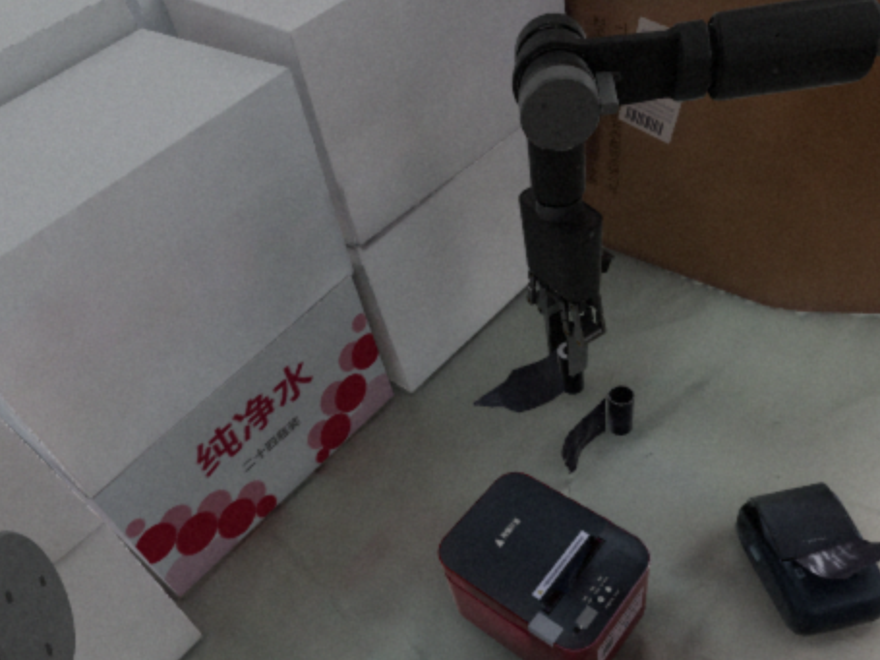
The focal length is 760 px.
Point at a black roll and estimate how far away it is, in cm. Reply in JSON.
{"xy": [546, 380], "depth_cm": 85.0}
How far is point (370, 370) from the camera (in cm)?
89.0
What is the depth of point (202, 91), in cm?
64.1
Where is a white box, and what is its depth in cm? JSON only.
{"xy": [132, 300], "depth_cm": 61.5}
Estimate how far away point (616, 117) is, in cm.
90.4
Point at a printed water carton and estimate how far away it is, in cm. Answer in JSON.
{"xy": [260, 444], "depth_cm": 80.2}
